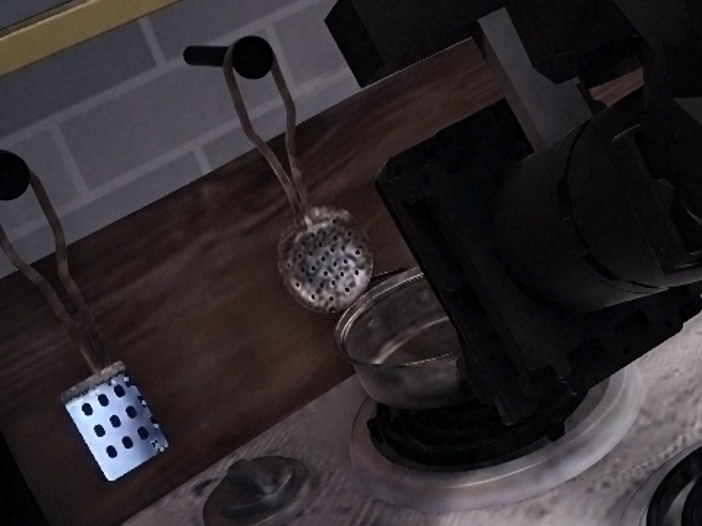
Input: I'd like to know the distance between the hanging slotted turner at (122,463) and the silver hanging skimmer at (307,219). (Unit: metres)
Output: 0.132 m or so.
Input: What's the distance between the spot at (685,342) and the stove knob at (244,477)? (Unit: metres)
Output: Straight line: 0.209 m.
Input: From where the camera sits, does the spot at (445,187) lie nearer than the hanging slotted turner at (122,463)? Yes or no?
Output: Yes.
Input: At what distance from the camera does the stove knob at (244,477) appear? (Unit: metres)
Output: Somewhere near 0.511 m.
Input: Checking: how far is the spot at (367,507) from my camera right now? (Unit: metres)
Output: Around 0.488 m.
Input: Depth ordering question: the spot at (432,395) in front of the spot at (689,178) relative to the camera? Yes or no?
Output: No.
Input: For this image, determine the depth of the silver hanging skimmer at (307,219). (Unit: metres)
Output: Approximately 0.509 m.
